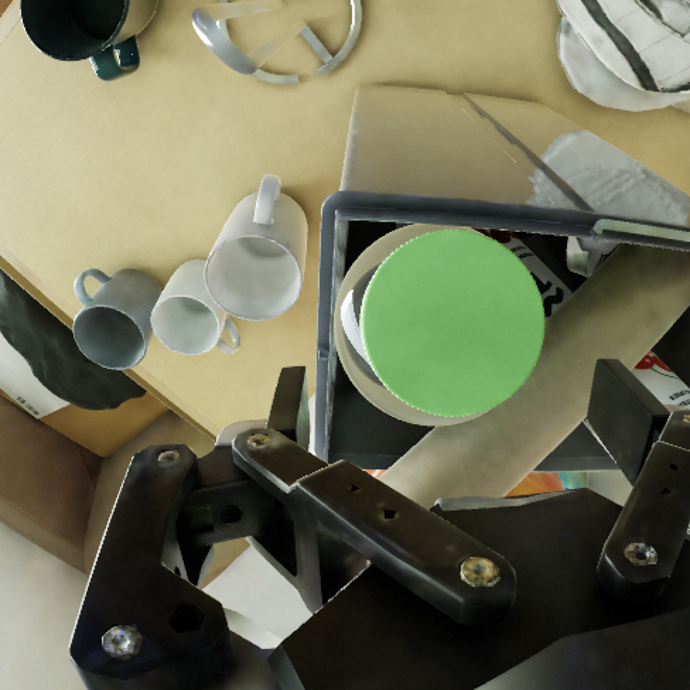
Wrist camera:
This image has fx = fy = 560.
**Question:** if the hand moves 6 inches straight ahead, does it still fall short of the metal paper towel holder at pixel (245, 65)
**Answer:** no

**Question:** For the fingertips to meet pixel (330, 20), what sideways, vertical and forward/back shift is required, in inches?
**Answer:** left by 1.9 inches, up by 7.0 inches, forward by 15.0 inches

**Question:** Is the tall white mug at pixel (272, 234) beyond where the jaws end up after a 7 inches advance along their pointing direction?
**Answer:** yes

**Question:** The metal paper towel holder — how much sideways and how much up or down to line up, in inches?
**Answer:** left by 2.9 inches, up by 4.0 inches

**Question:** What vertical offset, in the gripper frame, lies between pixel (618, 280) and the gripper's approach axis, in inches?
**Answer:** up by 0.3 inches

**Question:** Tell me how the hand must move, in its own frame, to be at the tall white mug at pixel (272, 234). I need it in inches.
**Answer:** left by 3.8 inches, down by 0.6 inches, forward by 12.3 inches

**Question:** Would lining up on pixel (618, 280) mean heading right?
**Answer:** yes

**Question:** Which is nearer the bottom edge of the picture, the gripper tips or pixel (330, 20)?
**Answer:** the gripper tips

